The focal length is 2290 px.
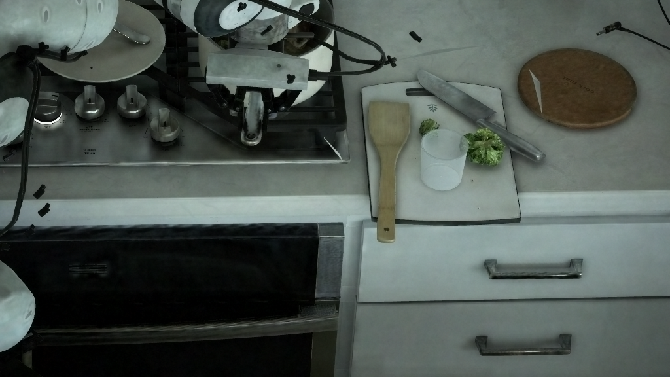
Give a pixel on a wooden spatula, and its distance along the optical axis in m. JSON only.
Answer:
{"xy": [387, 118], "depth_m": 3.405}

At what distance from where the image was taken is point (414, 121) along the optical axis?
341.5cm

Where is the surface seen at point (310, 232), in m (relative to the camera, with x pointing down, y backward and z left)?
(0.064, -3.367, 0.036)

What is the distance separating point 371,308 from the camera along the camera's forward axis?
3.487 metres

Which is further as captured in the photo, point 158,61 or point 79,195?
point 158,61

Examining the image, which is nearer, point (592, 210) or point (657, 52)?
point (592, 210)

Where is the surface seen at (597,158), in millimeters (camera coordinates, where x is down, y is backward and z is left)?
(-44, -3388, -388)

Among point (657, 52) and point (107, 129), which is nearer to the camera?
point (107, 129)

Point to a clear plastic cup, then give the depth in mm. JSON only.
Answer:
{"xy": [440, 164], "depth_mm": 3265}

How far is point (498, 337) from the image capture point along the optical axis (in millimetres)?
3551

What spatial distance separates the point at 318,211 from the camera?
3.317 m

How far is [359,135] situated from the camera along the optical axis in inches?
133.81

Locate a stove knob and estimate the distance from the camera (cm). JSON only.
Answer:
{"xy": [89, 105], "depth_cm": 334.2}

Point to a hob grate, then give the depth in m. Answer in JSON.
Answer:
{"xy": [338, 108], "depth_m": 3.369}

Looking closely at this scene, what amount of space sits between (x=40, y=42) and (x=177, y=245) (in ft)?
2.458

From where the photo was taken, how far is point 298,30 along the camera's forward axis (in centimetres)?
341.0

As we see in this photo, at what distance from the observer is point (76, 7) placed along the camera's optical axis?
2.688 metres

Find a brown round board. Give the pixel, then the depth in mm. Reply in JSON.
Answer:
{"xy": [568, 83], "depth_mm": 3498}

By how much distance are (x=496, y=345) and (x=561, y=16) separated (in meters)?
0.533

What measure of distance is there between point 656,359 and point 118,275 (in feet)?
2.859

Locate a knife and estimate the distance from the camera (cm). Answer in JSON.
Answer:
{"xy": [507, 137], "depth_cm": 337.6}

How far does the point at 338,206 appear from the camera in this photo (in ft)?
10.869

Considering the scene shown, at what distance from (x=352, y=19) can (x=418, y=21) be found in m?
0.104
